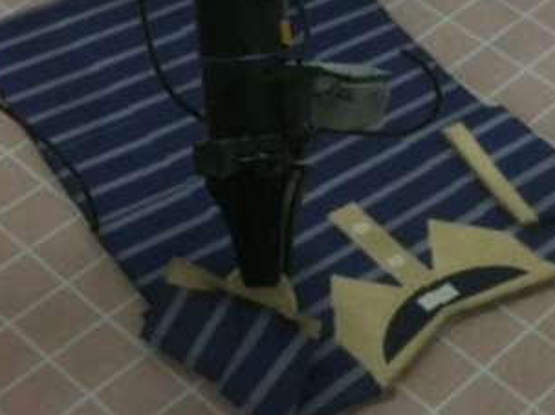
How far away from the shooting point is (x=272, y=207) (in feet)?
3.199

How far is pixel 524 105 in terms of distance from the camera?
1174 millimetres

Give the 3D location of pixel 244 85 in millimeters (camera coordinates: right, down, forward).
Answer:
(-20, -73, 967)

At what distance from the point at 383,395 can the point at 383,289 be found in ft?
0.263

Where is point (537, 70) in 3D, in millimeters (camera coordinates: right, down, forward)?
(192, -102, 1199)

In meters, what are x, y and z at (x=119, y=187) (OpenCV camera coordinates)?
(-0.106, -0.014, 1.102)

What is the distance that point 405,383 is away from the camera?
100.4 centimetres

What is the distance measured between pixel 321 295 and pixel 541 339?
0.467 feet

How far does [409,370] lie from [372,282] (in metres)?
0.069

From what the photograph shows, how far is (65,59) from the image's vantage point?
1187 mm

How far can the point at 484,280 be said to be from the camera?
3.458 feet

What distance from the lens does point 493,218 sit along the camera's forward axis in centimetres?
109.1

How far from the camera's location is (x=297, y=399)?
97.3 centimetres

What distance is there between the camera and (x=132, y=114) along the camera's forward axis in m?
1.150

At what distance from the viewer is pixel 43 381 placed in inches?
39.28
